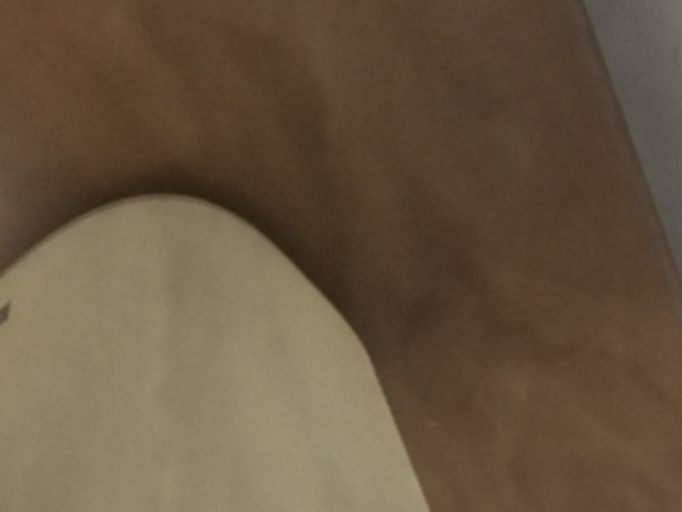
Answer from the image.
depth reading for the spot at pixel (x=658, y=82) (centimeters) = 37.9
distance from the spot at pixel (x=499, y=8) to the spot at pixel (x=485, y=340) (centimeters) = 11.2
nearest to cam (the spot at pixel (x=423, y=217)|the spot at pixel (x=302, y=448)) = spot at pixel (x=302, y=448)
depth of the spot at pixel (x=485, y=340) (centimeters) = 26.6
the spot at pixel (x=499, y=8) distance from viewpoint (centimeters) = 20.0
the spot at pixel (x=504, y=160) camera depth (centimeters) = 22.6
